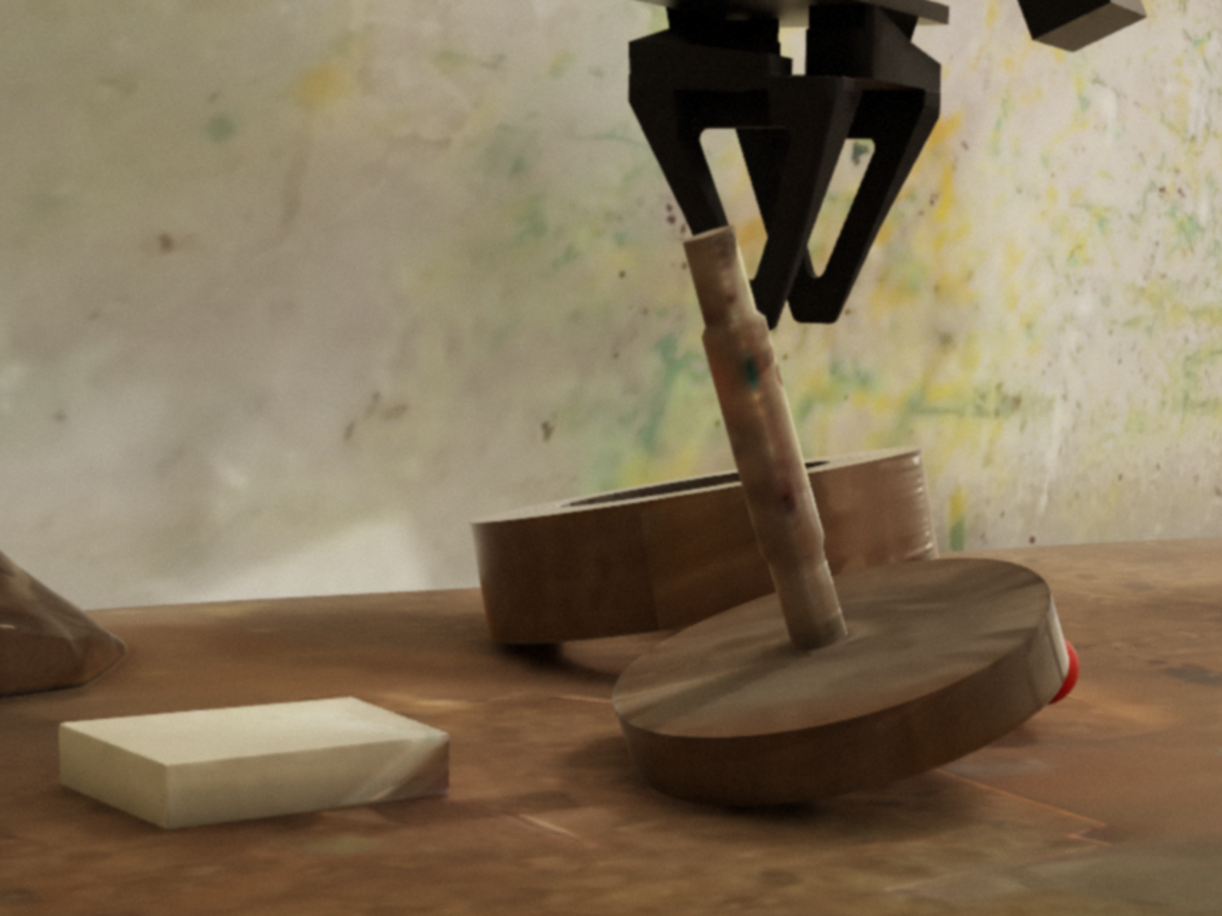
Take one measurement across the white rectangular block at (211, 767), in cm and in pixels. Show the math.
Physical span ≈ 8.4 cm
Edge pixels: (60, 781), (448, 746)
Span in the image = √((448 - 60)² + (781 - 746)²) = 390 px
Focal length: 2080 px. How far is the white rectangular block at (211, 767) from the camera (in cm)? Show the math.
Distance from the camera = focal length · physical span / span in the image = 2080 · 8.4 / 390 = 44.8 cm
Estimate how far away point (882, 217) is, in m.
0.671
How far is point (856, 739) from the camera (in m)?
0.430
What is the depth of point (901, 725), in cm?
43.0
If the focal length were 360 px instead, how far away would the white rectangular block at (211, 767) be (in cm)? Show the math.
Distance from the camera = focal length · physical span / span in the image = 360 · 8.4 / 390 = 7.8 cm
